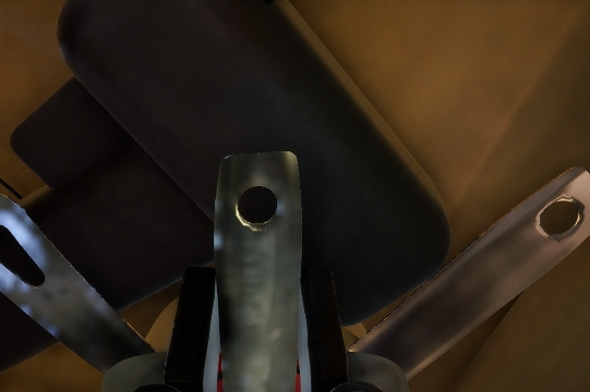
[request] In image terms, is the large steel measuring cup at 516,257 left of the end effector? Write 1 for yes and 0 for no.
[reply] 0
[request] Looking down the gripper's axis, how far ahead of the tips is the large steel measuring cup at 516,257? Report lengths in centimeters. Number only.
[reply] 1.6
